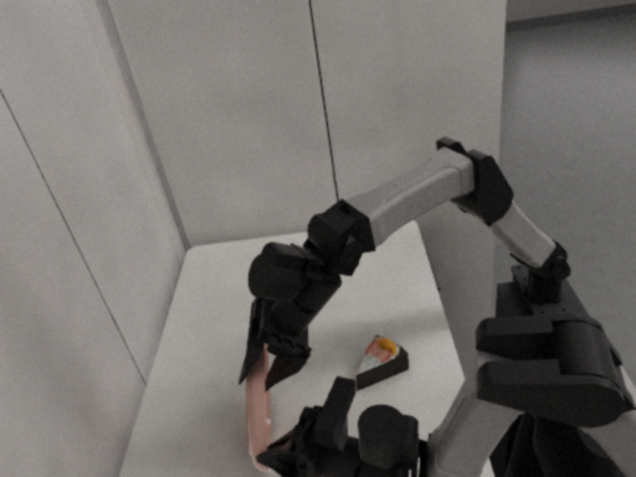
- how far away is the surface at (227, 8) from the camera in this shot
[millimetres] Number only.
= 1107
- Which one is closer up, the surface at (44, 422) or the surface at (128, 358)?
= surface at (44, 422)
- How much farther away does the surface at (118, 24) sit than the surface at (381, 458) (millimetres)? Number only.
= 479
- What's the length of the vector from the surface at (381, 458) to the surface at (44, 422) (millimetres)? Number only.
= 445
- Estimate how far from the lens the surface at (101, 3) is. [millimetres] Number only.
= 1127
